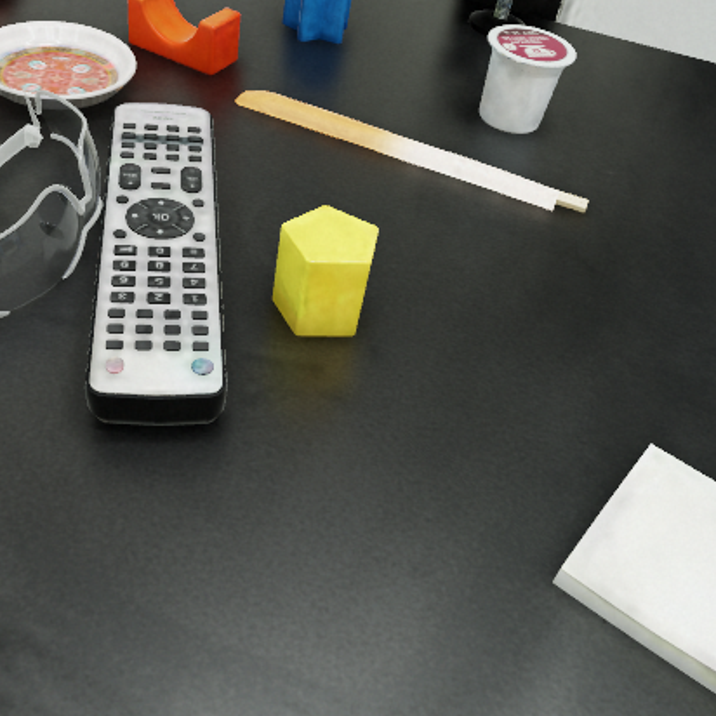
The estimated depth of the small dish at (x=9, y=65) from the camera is 19 in.
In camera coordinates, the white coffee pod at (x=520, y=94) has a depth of 20 in.
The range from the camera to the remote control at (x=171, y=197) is 15 in.
